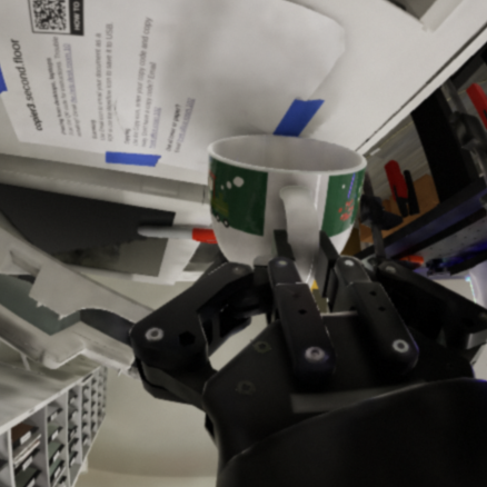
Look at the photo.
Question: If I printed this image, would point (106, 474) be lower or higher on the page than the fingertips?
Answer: lower

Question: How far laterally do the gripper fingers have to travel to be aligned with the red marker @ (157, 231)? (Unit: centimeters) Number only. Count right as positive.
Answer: -15.9

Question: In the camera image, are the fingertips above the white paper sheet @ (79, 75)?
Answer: no

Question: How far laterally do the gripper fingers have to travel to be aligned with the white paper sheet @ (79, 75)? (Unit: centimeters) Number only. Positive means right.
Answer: -16.3

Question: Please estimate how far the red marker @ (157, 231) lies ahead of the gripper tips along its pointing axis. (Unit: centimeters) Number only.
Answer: 24.5

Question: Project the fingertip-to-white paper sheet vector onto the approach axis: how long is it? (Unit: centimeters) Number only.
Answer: 7.2

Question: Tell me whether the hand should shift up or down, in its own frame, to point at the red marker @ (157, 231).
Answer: down

